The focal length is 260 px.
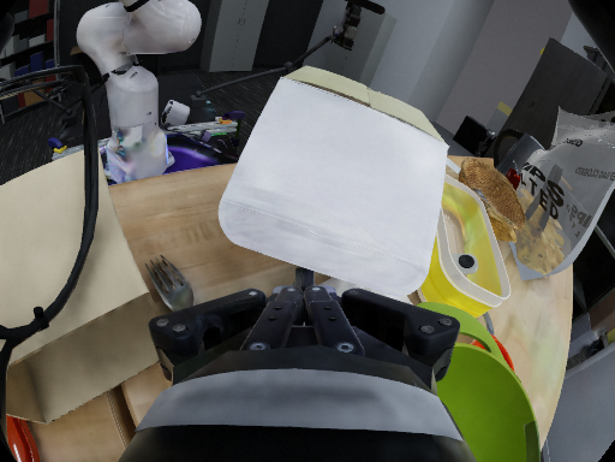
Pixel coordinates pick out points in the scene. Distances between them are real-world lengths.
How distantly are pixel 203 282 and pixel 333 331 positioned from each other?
17.2 cm

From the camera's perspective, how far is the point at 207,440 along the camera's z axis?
22 millimetres

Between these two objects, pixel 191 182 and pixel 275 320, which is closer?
pixel 275 320

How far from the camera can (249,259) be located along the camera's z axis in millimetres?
249

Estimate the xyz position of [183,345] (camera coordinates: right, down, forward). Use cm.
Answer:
(-4.4, 4.1, 7.8)

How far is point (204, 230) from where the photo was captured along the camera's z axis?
0.256 meters

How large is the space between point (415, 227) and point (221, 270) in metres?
0.173

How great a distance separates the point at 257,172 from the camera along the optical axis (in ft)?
0.547

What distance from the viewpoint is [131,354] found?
0.149m

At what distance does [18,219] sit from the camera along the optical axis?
0.284 feet

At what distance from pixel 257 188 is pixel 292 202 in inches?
0.98

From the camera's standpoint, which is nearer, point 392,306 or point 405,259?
point 392,306

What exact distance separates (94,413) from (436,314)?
234 millimetres

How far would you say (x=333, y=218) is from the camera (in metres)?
0.167

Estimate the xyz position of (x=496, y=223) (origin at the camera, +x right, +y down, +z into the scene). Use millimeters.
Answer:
(324, -13, 355)

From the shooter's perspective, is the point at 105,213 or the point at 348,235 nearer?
the point at 105,213

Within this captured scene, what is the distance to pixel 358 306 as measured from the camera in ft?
0.368

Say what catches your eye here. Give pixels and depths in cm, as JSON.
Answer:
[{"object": "wicker basket", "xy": [471, 173], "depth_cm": 50.2}, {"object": "silver metal utensil", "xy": [186, 294], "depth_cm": 18.6}, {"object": "white box", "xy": [348, 187], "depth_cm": 17.3}]
